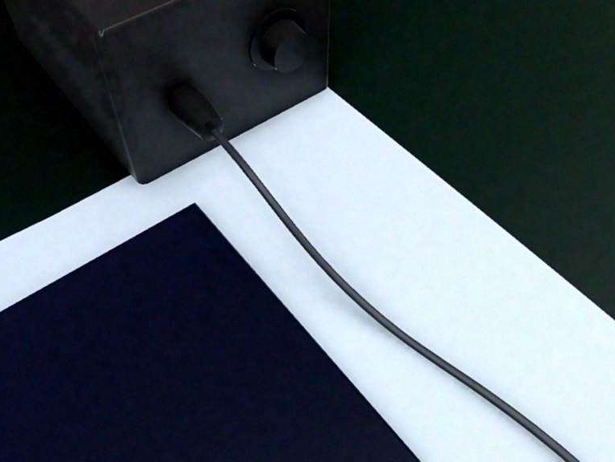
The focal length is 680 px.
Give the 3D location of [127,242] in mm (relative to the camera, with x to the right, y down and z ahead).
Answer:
(-92, 6, 345)

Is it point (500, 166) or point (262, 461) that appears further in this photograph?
point (500, 166)

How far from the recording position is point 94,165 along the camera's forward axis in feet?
1.265

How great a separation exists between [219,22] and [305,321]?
0.152m

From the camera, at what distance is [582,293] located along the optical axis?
1.094ft

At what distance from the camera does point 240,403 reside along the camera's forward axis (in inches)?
11.53

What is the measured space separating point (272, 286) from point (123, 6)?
0.148 metres

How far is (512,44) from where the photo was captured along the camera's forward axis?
450 mm

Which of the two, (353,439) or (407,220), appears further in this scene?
(407,220)

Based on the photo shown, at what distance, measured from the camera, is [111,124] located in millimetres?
357

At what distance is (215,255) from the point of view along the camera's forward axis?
1.116 feet

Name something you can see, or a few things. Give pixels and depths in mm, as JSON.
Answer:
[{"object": "dark grey cable", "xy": [453, 371], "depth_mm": 304}]

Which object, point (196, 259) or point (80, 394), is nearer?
point (80, 394)

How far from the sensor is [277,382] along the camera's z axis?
0.299 metres

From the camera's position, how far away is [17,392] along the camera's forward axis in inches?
11.66

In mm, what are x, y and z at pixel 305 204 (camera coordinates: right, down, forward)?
(-1, -15, 368)

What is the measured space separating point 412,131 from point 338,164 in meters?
0.051

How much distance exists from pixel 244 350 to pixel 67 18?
177mm
